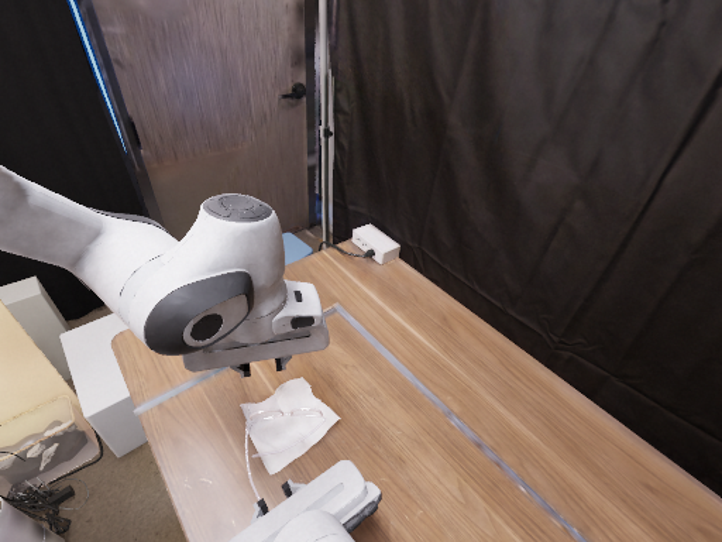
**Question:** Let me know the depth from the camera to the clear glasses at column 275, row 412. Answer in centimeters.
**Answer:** 67.1 cm.

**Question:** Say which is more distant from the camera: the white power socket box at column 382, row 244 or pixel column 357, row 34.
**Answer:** The white power socket box at column 382, row 244.

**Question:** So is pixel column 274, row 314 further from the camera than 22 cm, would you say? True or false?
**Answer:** True.

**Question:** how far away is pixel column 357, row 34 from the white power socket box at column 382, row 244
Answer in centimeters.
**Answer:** 52.5 cm.

